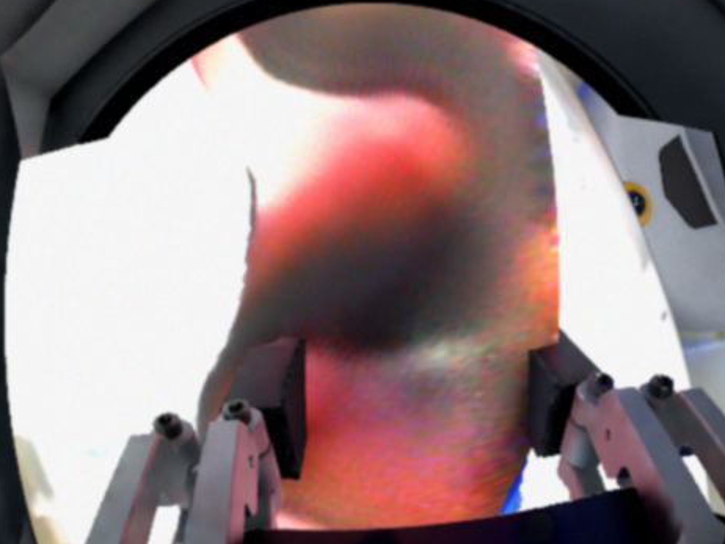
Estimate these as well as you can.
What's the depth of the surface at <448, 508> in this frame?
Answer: 3.2 inches.
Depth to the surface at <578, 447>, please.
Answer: 2.6 inches.
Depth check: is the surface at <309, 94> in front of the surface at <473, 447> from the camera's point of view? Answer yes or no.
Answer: No.
